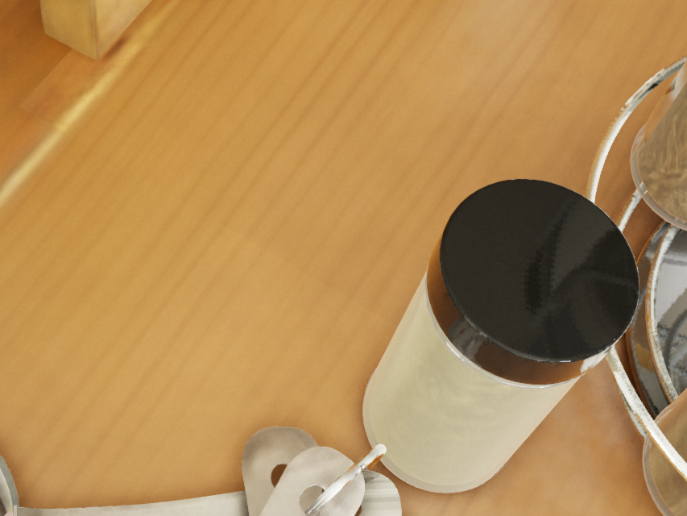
Distance of the surface at <569, 205> relative to the large steel measuring cup at <272, 443>? In cm, please. Digits only.
Answer: 9.1
nearer the camera? the surface at <391, 88> or the large steel measuring cup at <272, 443>
Answer: large steel measuring cup at <272, 443>
Next: the surface at <569, 205> or the surface at <617, 214>, which is closer to the camera?
Answer: surface at <569, 205>
Estimate depth: the surface at <387, 60>. In cm, please. Digits only.
Answer: 40.6
Distance of the surface at <205, 122> from camera < 16 centimeters?
Answer: no
Where along the depth axis is the surface at <606, 258>, counting from the camera? In cm, please. Digits only.
Answer: 27.4
If I'm looking through this camera, how far away is the surface at <222, 54>? In cm, please. Digits only.
Answer: 39.5
